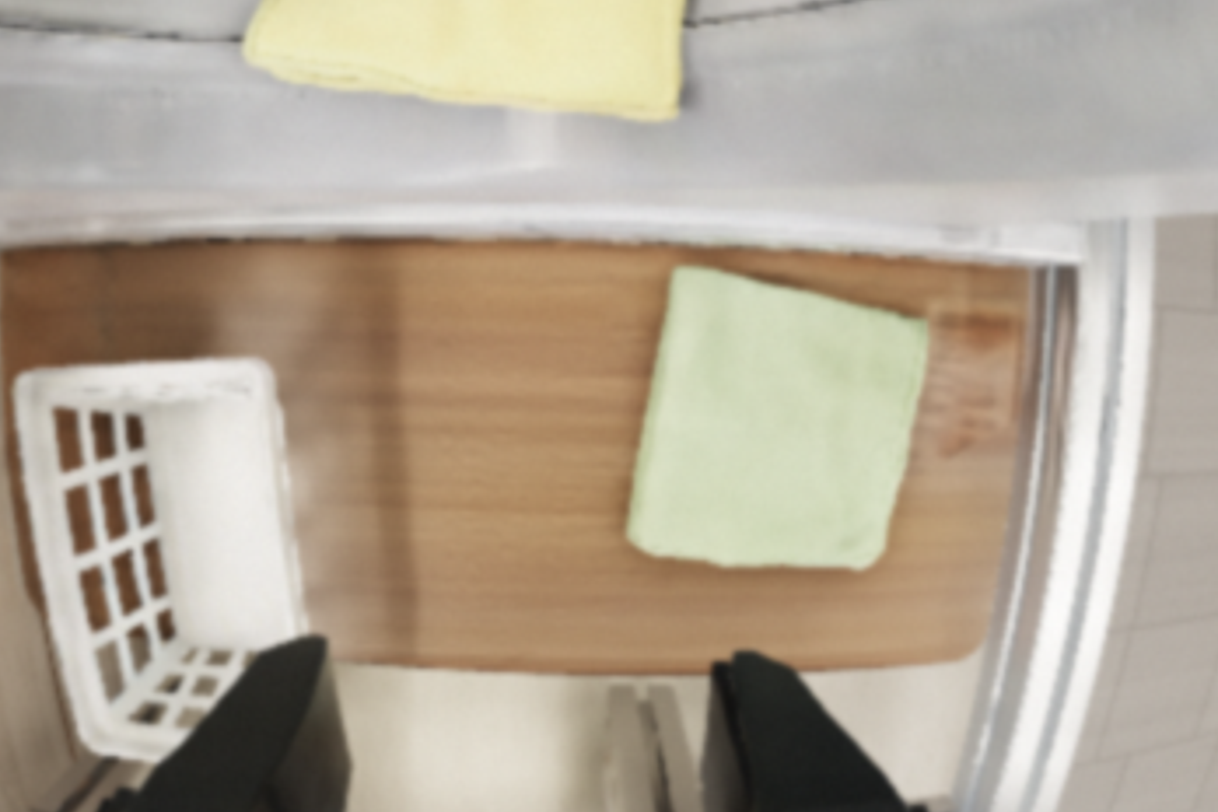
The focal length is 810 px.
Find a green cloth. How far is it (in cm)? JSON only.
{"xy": [792, 390], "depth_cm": 29.5}
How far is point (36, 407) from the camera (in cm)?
24.8
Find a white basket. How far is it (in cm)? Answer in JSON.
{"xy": [201, 498], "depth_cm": 30.7}
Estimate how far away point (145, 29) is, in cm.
16.3
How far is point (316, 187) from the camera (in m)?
0.210
